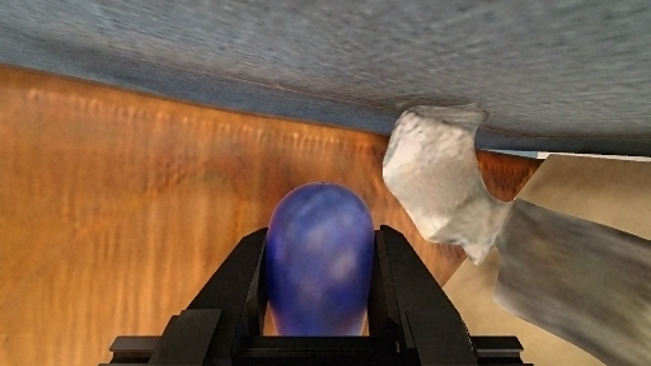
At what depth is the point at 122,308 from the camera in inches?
4.32

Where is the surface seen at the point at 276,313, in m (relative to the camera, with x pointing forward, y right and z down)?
(0.093, -0.016, 0.043)

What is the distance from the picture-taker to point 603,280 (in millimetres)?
115

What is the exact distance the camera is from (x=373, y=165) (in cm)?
14.0

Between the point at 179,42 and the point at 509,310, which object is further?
the point at 509,310

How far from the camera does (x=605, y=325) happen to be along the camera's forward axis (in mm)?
104

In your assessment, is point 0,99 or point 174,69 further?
point 174,69

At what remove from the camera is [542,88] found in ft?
0.281

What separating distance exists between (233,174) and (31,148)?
65 millimetres

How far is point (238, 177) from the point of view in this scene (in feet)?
0.389

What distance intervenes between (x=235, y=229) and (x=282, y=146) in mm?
40

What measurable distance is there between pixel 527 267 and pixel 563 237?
0.023 metres

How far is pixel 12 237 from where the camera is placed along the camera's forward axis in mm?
96

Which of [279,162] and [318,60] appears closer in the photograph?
[318,60]

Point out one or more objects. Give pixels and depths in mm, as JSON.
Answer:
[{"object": "purple toy eggplant", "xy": [322, 290], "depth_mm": 85}]

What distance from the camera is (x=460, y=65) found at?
0.075 meters

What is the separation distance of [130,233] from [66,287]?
0.028 metres

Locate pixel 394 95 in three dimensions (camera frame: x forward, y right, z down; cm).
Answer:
(12.5, 3.0, -3.8)
